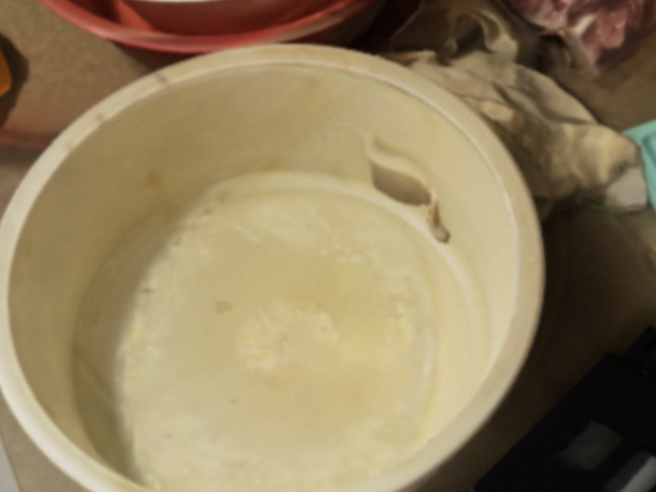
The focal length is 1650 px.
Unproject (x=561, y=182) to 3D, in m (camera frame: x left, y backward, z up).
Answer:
(-0.157, -1.116, 0.043)

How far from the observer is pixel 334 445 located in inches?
41.28

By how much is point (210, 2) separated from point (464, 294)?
261 mm

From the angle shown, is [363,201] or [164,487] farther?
[363,201]

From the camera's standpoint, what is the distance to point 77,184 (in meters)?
1.07

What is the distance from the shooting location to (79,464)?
94.0cm

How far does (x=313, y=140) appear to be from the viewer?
3.701 feet

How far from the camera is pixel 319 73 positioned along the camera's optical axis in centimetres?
108.4

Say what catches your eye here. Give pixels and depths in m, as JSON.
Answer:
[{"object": "cream plastic basin", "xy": [191, 199], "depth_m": 1.154}]

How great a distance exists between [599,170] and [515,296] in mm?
183

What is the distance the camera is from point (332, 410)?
1.06 m

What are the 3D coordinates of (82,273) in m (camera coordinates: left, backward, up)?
(0.165, -1.105, -0.019)

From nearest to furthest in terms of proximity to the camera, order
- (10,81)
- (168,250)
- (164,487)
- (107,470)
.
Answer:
(107,470)
(164,487)
(168,250)
(10,81)

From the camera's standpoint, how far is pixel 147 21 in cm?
122.4

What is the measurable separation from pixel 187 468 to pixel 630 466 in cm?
35.1

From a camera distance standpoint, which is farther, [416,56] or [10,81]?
[10,81]

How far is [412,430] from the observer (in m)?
1.05

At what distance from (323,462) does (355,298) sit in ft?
0.40
